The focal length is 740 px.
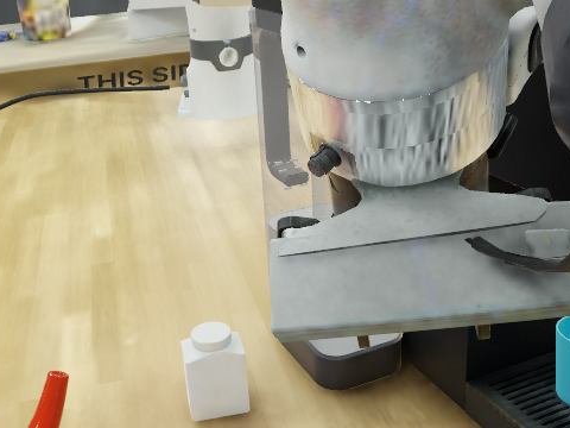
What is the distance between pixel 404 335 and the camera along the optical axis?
62.4 cm

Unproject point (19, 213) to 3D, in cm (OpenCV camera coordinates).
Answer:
(-35.8, -0.1, 98.9)

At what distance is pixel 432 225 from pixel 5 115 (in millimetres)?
1365

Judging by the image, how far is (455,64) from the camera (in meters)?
0.262

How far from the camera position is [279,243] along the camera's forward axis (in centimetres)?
28.8

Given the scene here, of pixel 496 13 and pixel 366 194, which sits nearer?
pixel 496 13

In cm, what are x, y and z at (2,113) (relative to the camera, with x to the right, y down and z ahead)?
(-57.6, -20.5, 149.8)

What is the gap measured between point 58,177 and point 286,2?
3.005 feet

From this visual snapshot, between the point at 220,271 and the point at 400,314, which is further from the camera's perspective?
the point at 220,271

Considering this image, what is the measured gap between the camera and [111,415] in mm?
584

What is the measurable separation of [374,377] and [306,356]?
0.057m

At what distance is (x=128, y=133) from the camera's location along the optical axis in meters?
1.311

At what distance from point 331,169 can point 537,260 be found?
9.3 cm

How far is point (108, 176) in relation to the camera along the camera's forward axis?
3.631 feet

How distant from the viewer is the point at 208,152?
1.186m

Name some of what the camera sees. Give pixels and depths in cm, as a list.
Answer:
- white small bottle [210, 371]: 55.7 cm
- red teapot [42, 417]: 45.8 cm

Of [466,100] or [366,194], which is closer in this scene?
[466,100]

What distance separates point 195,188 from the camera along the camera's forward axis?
104.1cm
